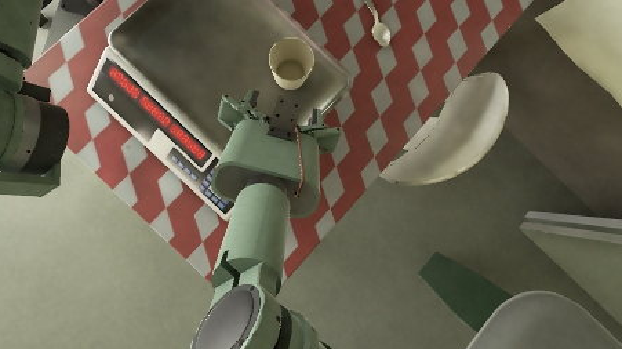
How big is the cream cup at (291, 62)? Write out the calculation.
True size ≈ 8.0 cm
Edges: (291, 37), (291, 89)
Size in pixels = 89 − 37 = 52 px
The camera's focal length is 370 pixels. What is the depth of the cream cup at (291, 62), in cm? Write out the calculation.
Distance = focal length × true size / size in pixels = 370 × 8.0 / 52 = 56.9 cm
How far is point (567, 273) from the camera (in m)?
1.527
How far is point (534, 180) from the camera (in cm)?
155.9
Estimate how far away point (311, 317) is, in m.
1.391
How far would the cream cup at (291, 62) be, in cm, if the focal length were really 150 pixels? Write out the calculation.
Distance = focal length × true size / size in pixels = 150 × 8.0 / 52 = 23.1 cm
